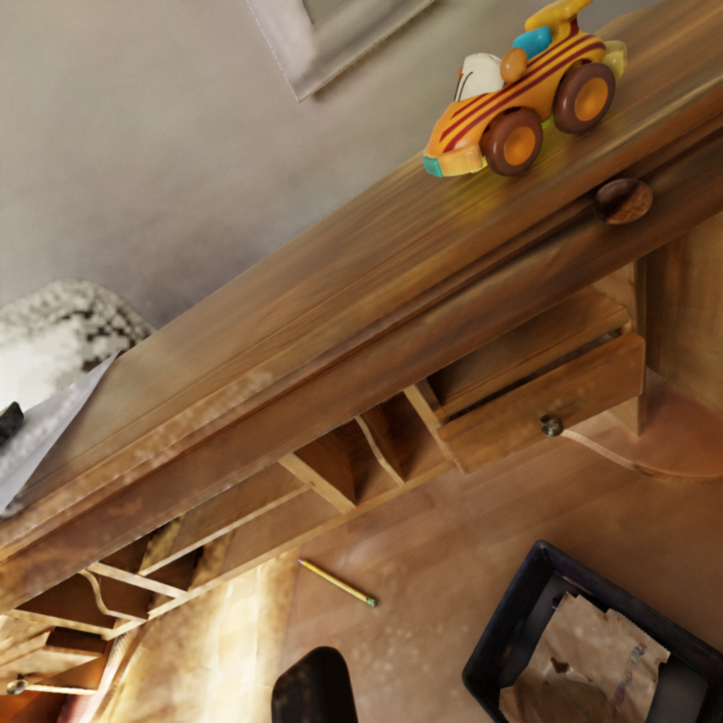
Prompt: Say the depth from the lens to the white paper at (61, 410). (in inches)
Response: Measured from the camera, the white paper at (61, 410) is 15 inches away.

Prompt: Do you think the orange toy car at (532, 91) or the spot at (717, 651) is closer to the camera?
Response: Of the orange toy car at (532, 91) and the spot at (717, 651), the shallower in depth is the orange toy car at (532, 91).

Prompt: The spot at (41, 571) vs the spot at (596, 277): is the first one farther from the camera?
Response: Yes

